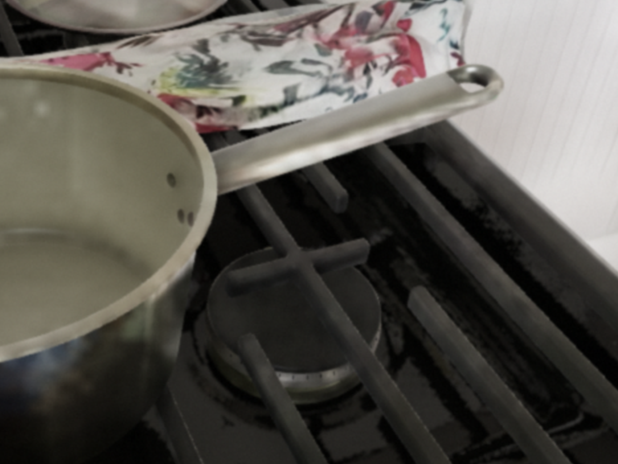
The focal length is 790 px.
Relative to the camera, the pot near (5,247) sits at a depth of 417 mm.
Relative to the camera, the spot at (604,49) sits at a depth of 1416 mm.
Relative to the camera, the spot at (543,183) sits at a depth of 1581 mm.
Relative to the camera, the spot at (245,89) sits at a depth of 552 mm.
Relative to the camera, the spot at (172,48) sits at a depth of 579 mm.
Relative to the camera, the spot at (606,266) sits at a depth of 466 mm.
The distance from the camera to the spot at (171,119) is 355 mm.
